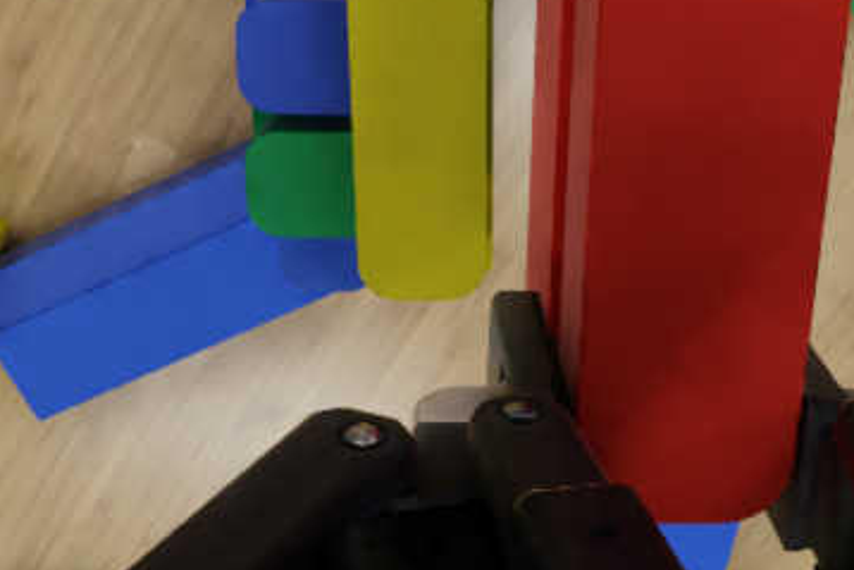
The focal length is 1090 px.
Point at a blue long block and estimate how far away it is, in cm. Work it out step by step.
Location: (168, 306)
Opposite edges: (109, 205), (180, 359)
Apparent span = √((180 − 109)² + (359 − 205)²) = 170 px
Physical span ≈ 6.2 cm
Distance = focal length × physical span ÷ apparent span = 1090 × 6.2 ÷ 170 = 39.8 cm
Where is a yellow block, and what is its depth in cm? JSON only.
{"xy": [447, 65], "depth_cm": 22.2}
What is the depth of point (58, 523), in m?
0.461
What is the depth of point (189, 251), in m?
0.387
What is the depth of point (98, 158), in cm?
40.9
